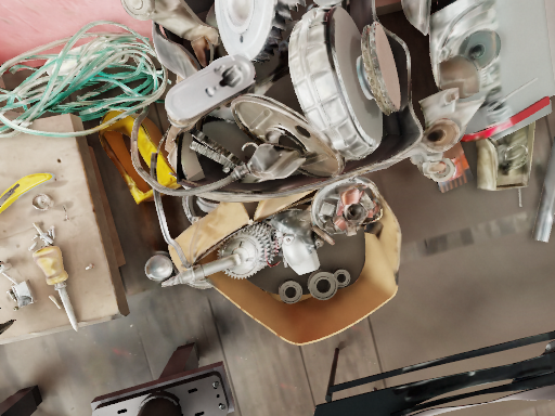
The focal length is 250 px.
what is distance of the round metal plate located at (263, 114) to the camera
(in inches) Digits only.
11.2
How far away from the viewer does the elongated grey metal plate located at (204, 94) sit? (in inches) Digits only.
12.0
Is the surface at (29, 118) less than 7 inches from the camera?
No
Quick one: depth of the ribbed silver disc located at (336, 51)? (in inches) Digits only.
9.3
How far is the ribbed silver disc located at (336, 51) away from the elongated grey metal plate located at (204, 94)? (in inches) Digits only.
6.3
